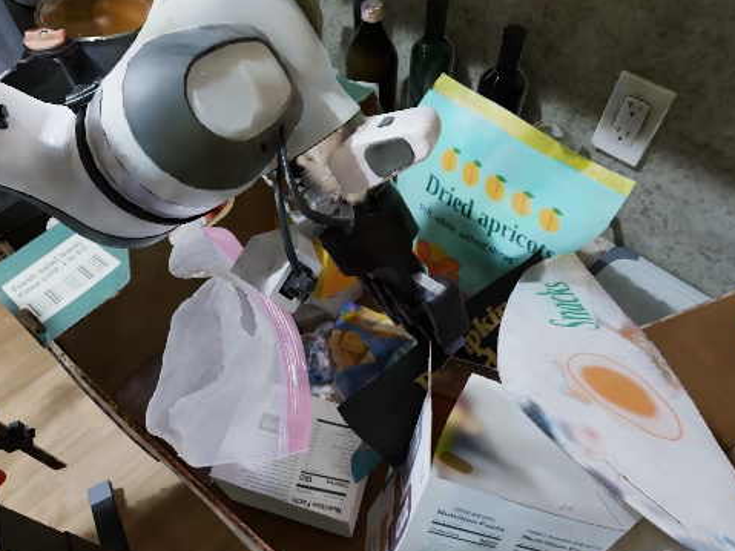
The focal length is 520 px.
Would you say the plastic zip bag at (x=234, y=381) lies more than 0.69 meters from where the camera is? (Y/N) N.
In terms of distance from the camera, does point (x=204, y=40) exceed point (x=438, y=266)? (Y/N) N.
What's the distance to point (x=570, y=315) from the camera position, in m? Round it. Number only. 0.41
